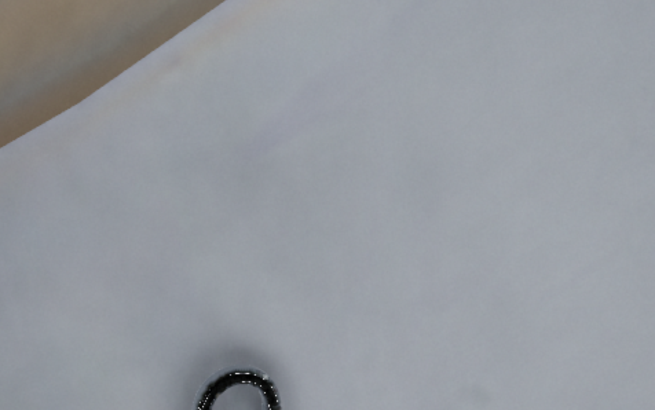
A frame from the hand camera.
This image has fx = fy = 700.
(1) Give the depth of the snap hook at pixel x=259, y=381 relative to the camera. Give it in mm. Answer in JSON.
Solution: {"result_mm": 177}
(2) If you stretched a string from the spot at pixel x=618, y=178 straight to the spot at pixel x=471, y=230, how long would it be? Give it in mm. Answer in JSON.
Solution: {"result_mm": 40}
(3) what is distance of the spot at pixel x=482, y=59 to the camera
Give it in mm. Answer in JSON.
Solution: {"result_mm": 179}
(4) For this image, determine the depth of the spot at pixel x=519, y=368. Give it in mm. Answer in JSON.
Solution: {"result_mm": 191}
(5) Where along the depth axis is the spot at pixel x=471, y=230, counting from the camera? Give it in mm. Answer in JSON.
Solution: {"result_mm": 185}
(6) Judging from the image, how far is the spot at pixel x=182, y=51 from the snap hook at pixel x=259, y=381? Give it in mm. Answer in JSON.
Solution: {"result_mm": 86}
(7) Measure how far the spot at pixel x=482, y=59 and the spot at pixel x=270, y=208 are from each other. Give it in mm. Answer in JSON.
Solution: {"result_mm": 66}
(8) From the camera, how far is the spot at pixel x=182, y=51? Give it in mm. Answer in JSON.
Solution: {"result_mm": 173}
